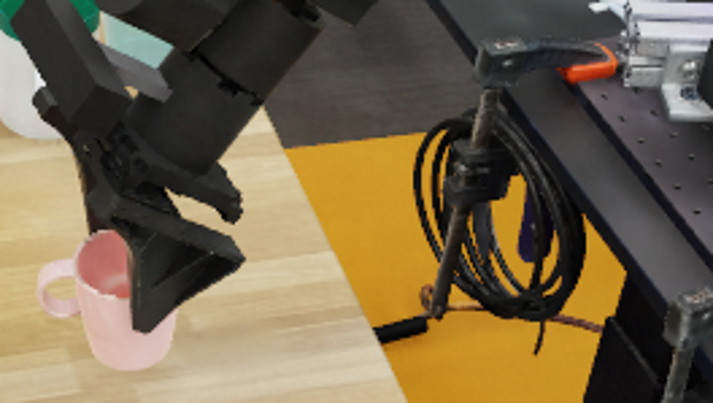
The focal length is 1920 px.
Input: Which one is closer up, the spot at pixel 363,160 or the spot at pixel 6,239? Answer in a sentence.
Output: That would be the spot at pixel 6,239.
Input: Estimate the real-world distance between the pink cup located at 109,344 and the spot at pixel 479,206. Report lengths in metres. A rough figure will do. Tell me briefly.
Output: Looks like 0.4 meters.
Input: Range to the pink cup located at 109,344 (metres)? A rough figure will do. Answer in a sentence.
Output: That's 1.1 meters.
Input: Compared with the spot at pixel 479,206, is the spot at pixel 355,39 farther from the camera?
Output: yes
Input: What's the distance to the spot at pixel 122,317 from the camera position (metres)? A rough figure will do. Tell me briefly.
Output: Looks like 1.1 meters.
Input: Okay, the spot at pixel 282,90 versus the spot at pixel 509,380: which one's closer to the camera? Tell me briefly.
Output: Should be the spot at pixel 509,380.
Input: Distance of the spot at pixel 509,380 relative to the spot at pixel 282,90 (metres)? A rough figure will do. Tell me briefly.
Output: 0.6 meters
